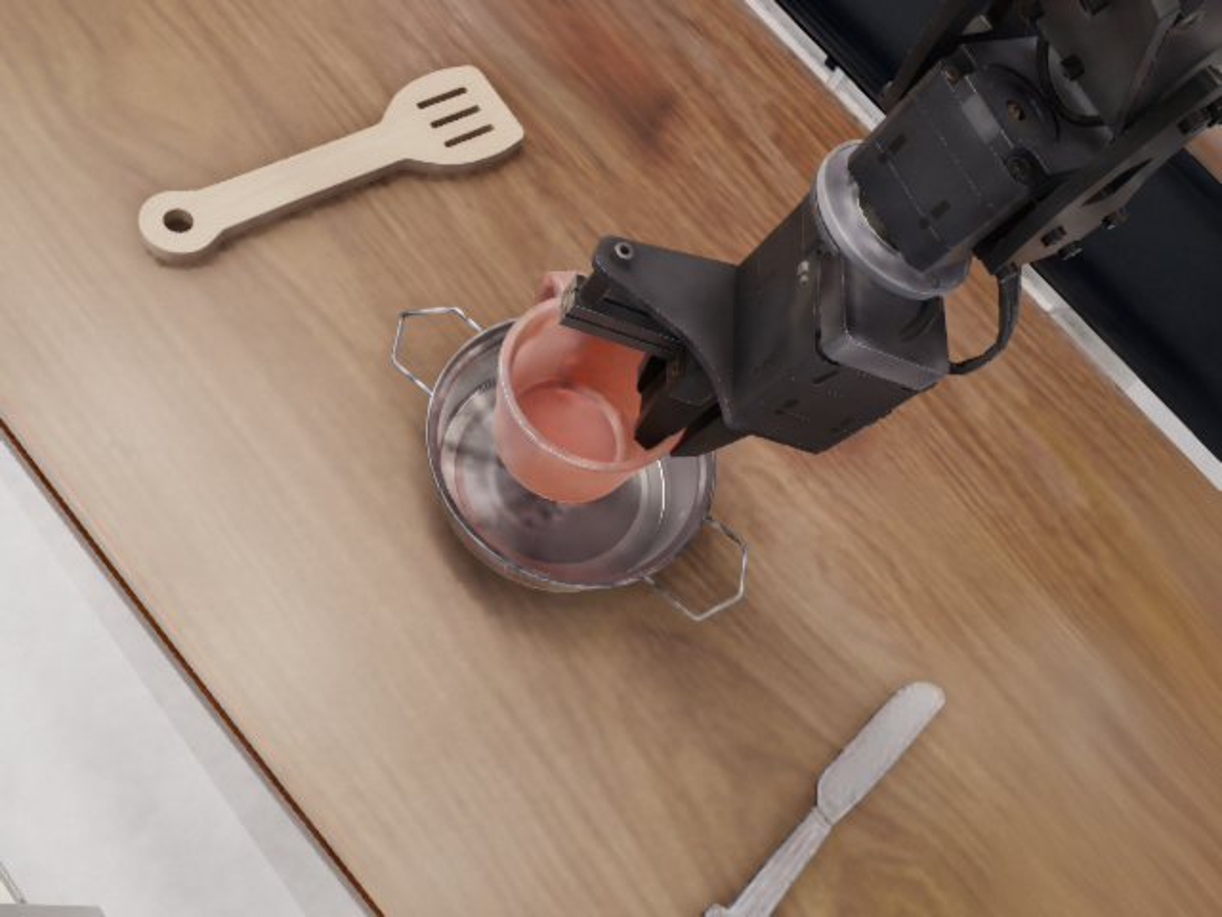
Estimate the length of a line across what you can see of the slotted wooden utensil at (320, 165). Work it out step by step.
Real size ~ 15.0 cm
Edges: (139, 226), (503, 104)
Size in pixels = sqrt((503 - 139)**2 + (226 - 104)**2) = 384 px
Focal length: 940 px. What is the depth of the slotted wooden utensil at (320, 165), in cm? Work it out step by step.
Depth = focal length * real size / size in pixels = 940 * 15.0 / 384 = 36.7 cm
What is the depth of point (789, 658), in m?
0.337
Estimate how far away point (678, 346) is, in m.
0.247
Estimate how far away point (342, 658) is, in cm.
28.9
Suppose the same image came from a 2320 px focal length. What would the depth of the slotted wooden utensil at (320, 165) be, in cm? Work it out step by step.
Depth = focal length * real size / size in pixels = 2320 * 15.0 / 384 = 90.6 cm
